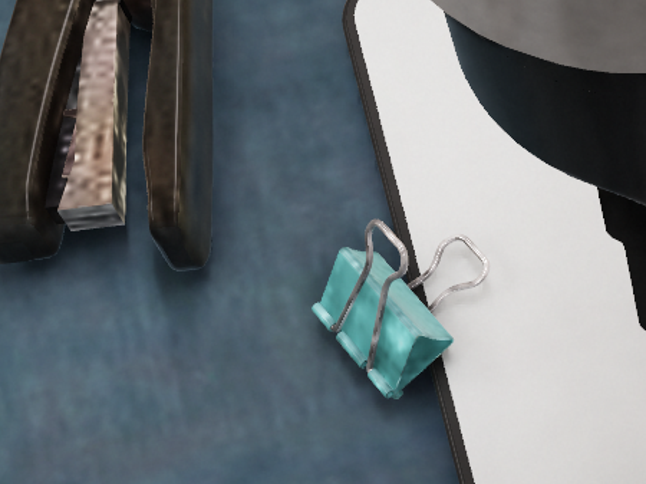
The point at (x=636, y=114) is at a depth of 32.4 centimeters.
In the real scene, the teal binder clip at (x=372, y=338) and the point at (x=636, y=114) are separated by 22.8 centimeters, point to point.
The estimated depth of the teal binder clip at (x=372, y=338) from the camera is 54.7 centimeters.
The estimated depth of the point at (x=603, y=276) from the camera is 55.2 centimeters.
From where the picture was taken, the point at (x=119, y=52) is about 59.7 centimeters away.
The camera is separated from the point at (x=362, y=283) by 54.6 centimeters.
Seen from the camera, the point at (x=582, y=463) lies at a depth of 53.2 centimeters.
